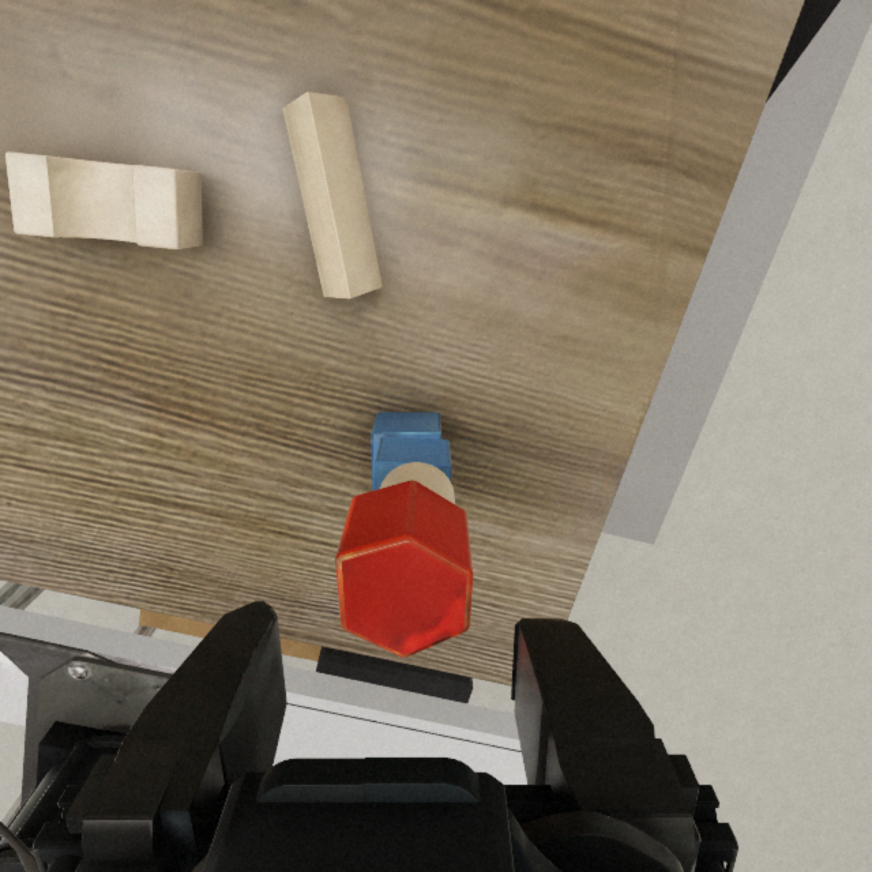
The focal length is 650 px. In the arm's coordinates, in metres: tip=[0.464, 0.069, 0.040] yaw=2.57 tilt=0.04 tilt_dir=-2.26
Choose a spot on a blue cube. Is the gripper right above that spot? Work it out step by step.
Blue cube: at (432, 455)
Going straight down, the gripper lands at: (407, 556)
Gap right in the picture: about 0.007 m
Gap up in the picture: about -0.002 m
Picture right, in the arm's axes = (cos(yaw), sin(yaw)) = (cos(2.57), sin(2.57)) = (-0.841, 0.541)
Picture up, in the arm's axes = (-sin(yaw), cos(yaw)) = (-0.541, -0.841)
Move = gap right * picture right + gap up * picture up = 0.007 * (-0.841, 0.541) + (-0.002) * (-0.541, -0.841) = (-0.005, 0.005) m
New position = tip + move = (0.464, 0.069) + (-0.005, 0.005) = (0.459, 0.074) m
Distance to move = sqrt((-0.005)^2 + 0.005^2) = 0.007 m
Lined up (within 0.02 m)? 0.007 < 0.02, so yes
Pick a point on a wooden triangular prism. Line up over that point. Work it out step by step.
Wooden triangular prism: at (333, 230)
Going straight down, the gripper lands at: (407, 556)
Gap right in the picture: about -0.032 m
Gap up in the picture: about 0.082 m
Picture right, in the arm's axes = (cos(yaw), sin(yaw)) = (cos(2.57), sin(2.57)) = (-0.841, 0.541)
Picture up, in the arm's axes = (-sin(yaw), cos(yaw)) = (-0.541, -0.841)
Move = gap right * picture right + gap up * picture up = -0.032 * (-0.841, 0.541) + 0.082 * (-0.541, -0.841) = (-0.017, -0.086) m
New position = tip + move = (0.464, 0.069) + (-0.017, -0.086) = (0.447, -0.017) m
Distance to move = sqrt((-0.017)^2 + (-0.086)^2) = 0.088 m
Lined up to begin with (within 0.02 m)? 0.088 >= 0.02, so no
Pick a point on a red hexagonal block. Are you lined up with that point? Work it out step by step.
Red hexagonal block: at (416, 578)
Going straight down, the gripper lands at: (407, 556)
Gap right in the picture: about 0.002 m
Gap up in the picture: about -0.007 m
Picture right, in the arm's axes = (cos(yaw), sin(yaw)) = (cos(2.57), sin(2.57)) = (-0.841, 0.541)
Picture up, in the arm's axes = (-sin(yaw), cos(yaw)) = (-0.541, -0.841)
Move = gap right * picture right + gap up * picture up = 0.002 * (-0.841, 0.541) + (-0.007) * (-0.541, -0.841) = (0.002, 0.007) m
New position = tip + move = (0.464, 0.069) + (0.002, 0.007) = (0.466, 0.076) m
Distance to move = sqrt(0.002^2 + 0.007^2) = 0.007 m
Lined up (within 0.02 m)? 0.007 < 0.02, so yes
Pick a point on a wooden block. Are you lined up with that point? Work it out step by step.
Wooden block: at (164, 206)
Going straight down, the gripper lands at: (407, 556)
Gap right in the picture: about -0.093 m
Gap up in the picture: about 0.090 m
Picture right, in the arm's axes = (cos(yaw), sin(yaw)) = (cos(2.57), sin(2.57)) = (-0.841, 0.541)
Picture up, in the arm's axes = (-sin(yaw), cos(yaw)) = (-0.541, -0.841)
Move = gap right * picture right + gap up * picture up = -0.093 * (-0.841, 0.541) + 0.090 * (-0.541, -0.841) = (0.030, -0.126) m
New position = tip + move = (0.464, 0.069) + (0.030, -0.126) = (0.494, -0.057) m
Distance to move = sqrt(0.030^2 + (-0.126)^2) = 0.130 m
Lined up (within 0.02 m)? 0.130 >= 0.02, so no
